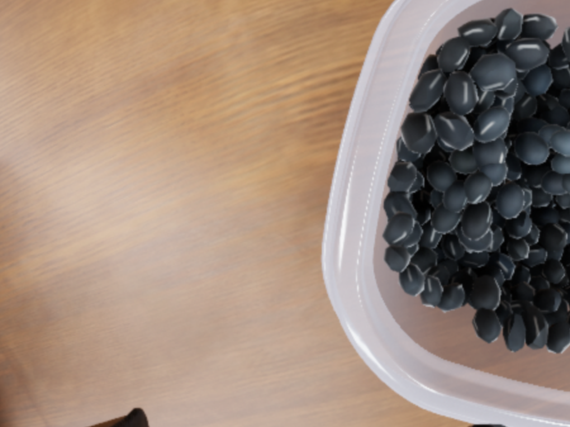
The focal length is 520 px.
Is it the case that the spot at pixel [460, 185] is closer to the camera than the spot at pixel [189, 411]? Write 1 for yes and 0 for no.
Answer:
1
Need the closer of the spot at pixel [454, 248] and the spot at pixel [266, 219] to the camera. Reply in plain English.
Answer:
In the depth comparison of the spot at pixel [454, 248] and the spot at pixel [266, 219], the closer one is the spot at pixel [454, 248].
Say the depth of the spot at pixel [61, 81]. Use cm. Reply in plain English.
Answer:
The spot at pixel [61, 81] is at a depth of 18.9 cm.
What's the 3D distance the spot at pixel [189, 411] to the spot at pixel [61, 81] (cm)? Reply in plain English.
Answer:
Taking depth into account, the spot at pixel [189, 411] and the spot at pixel [61, 81] are 14.6 cm apart.
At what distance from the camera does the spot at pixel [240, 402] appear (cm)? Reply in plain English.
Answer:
From the viewpoint of this photo, the spot at pixel [240, 402] is 20.8 cm away.
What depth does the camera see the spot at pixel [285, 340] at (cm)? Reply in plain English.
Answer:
Measured from the camera, the spot at pixel [285, 340] is 19.8 cm away.
